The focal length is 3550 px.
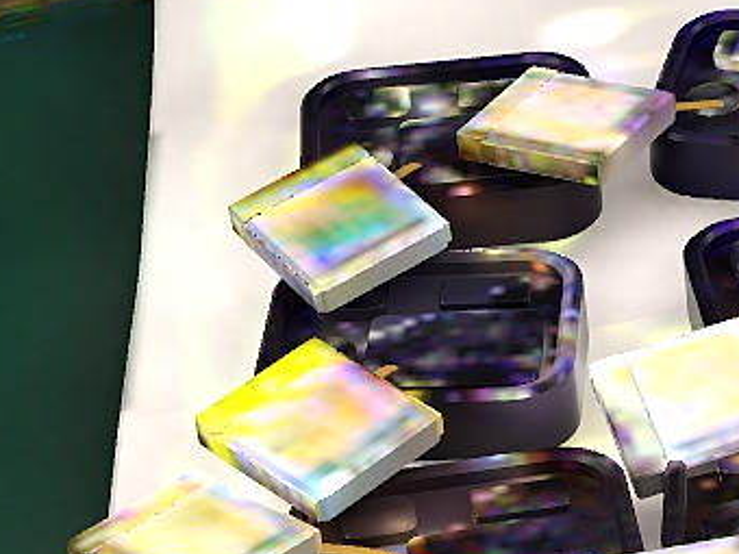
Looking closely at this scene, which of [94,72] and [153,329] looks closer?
[153,329]

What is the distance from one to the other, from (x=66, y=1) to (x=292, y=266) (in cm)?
13.7

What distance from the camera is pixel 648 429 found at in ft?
1.689

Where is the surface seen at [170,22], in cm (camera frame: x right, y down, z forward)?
(-3.6, -4.6, 64.8)

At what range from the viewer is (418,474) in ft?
1.687

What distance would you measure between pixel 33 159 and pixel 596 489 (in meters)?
0.160

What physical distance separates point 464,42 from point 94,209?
73 millimetres

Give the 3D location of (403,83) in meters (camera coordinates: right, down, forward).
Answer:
(0.006, -0.033, 0.606)

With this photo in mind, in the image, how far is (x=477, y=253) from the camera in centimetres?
56.0

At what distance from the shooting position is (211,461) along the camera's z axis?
0.544 meters

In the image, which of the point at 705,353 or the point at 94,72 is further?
the point at 94,72

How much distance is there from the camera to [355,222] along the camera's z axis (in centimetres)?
55.6

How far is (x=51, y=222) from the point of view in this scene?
61.6 cm

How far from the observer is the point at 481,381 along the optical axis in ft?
1.750

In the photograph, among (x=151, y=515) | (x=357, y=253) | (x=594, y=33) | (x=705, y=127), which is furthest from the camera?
(x=594, y=33)

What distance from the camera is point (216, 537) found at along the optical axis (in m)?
0.494

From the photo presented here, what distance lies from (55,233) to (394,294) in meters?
0.080

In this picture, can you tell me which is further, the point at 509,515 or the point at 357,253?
the point at 357,253

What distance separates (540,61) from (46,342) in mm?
96

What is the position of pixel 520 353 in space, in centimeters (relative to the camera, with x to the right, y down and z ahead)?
(2.3, 1.2, 53.8)

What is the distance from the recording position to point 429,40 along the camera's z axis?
63.4 centimetres

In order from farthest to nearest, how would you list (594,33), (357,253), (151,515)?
(594,33) → (357,253) → (151,515)

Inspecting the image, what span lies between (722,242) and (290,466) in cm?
9.1
